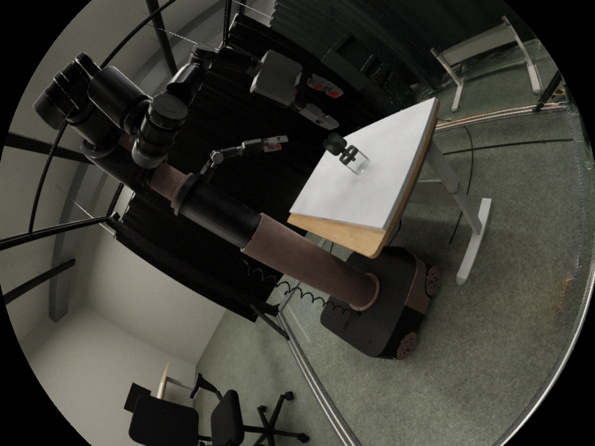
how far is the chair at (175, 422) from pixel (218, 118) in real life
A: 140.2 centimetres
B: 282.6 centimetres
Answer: B
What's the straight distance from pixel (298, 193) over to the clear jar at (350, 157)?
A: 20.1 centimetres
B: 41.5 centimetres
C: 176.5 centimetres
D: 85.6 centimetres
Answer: C
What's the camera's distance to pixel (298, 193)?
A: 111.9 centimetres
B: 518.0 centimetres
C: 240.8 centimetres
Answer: C
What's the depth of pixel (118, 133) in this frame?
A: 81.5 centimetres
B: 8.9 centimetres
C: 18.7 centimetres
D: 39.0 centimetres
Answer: D
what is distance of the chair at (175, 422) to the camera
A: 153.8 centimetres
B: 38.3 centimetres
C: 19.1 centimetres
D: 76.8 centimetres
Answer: D
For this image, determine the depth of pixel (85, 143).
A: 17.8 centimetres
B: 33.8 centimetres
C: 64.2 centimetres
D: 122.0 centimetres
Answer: B
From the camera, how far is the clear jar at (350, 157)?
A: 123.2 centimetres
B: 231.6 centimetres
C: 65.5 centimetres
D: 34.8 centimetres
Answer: C
